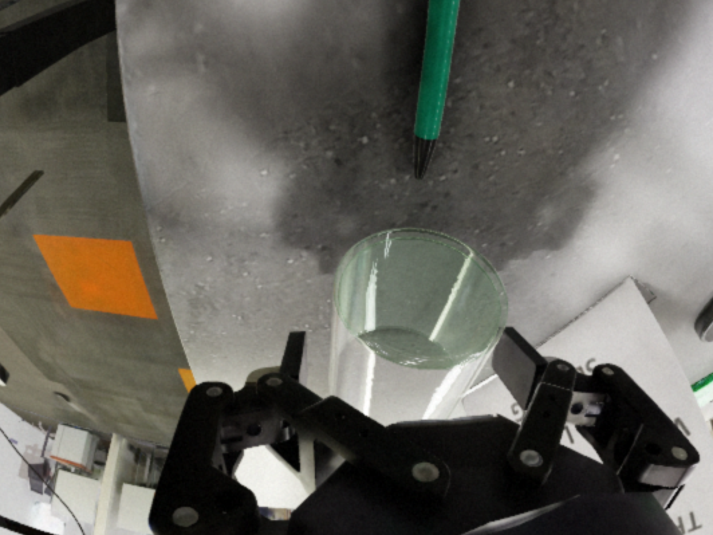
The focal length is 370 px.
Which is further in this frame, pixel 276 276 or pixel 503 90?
pixel 276 276

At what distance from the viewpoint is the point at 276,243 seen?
0.606 feet

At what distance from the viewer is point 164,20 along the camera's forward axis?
3.90 inches

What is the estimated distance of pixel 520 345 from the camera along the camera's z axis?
0.454 feet

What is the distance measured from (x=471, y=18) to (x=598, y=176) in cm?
10.5

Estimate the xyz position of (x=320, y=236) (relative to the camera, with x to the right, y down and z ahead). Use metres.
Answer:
(-0.018, -0.015, 0.183)

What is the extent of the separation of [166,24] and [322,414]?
139 mm

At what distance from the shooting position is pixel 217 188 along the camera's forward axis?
15.7cm

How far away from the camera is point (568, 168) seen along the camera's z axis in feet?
0.508

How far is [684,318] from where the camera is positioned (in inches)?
10.74

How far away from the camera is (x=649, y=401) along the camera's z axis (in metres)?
0.088

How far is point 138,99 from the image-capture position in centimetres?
12.0

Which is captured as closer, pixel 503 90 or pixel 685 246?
pixel 503 90

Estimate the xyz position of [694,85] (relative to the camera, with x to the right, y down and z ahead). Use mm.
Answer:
(170, -93, 112)

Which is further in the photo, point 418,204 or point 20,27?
point 20,27

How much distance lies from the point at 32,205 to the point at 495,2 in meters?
1.896

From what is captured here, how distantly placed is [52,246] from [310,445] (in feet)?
6.562
